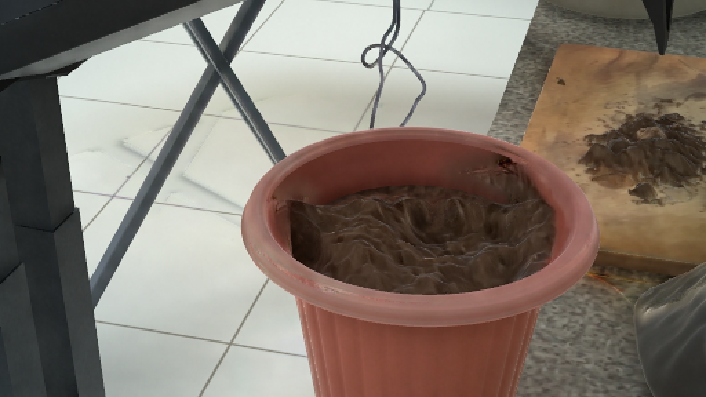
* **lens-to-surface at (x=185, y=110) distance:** 2092mm
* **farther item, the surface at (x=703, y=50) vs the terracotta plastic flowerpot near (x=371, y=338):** the surface at (x=703, y=50)
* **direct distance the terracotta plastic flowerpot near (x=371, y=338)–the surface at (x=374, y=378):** 26mm
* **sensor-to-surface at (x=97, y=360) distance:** 1178mm
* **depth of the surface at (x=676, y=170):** 839mm
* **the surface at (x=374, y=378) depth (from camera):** 562mm
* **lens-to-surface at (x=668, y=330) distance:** 651mm
